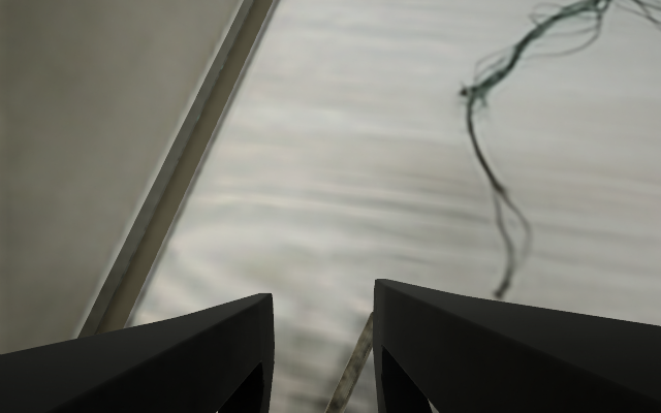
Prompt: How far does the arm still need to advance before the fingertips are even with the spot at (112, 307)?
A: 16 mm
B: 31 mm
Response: B

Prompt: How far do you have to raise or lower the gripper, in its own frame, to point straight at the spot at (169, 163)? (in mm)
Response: 18 mm up.

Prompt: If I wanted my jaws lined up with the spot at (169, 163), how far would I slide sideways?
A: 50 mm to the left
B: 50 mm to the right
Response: A

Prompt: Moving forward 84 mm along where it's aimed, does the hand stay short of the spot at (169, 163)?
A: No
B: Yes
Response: A

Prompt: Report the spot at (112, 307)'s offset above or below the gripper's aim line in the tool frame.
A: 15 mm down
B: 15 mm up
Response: A

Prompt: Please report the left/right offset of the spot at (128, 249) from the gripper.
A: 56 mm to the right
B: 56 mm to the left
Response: B

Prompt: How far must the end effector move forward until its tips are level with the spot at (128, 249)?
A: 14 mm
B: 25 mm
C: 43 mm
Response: C

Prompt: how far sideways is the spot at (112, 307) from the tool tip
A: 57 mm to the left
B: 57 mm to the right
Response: A

